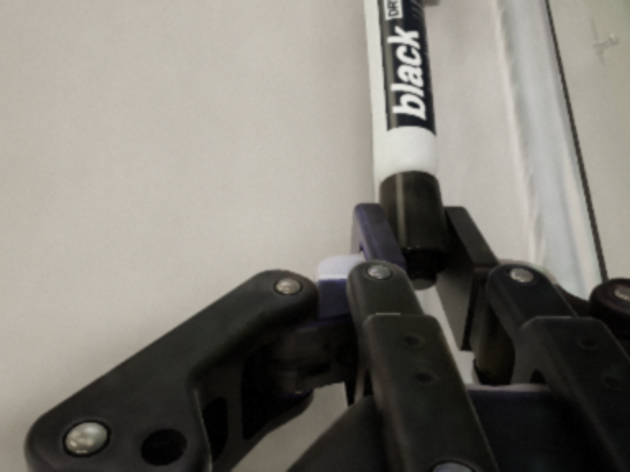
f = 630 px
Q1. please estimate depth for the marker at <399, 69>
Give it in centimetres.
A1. Depth: 17.3 centimeters.

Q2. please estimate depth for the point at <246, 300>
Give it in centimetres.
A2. Depth: 11.1 centimeters.

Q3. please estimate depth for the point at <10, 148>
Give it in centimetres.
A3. Depth: 12.7 centimeters.

